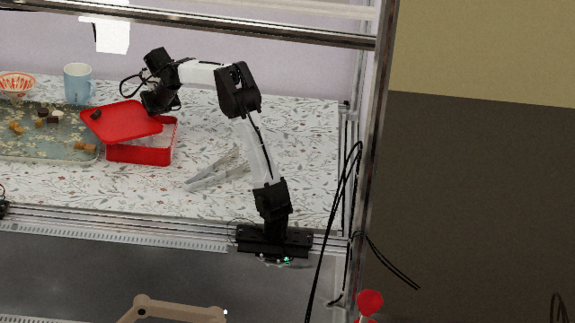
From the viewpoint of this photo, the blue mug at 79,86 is 13.6 ft away.
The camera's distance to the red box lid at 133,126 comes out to 13.0 ft.
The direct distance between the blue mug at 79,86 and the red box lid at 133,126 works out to 1.0 ft.
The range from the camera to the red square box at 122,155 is 12.9 ft.
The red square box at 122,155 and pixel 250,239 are 1.7 ft apart.
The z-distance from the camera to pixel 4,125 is 13.3 ft.
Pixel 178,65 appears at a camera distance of 12.3 ft.
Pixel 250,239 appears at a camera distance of 12.0 ft.
